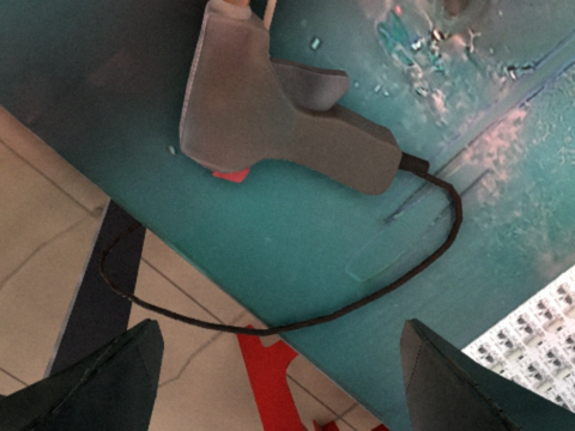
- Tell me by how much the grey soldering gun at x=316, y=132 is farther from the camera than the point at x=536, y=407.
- By about 8.8 inches.
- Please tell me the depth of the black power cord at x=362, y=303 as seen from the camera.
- 15.4 inches from the camera.
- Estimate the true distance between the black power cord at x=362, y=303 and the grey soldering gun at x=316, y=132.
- approx 5.4 inches
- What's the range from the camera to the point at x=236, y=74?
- 11.2 inches or so.
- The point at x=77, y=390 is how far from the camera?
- That's 3.8 inches.
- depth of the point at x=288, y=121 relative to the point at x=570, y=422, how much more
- Approximately 8.8 inches.
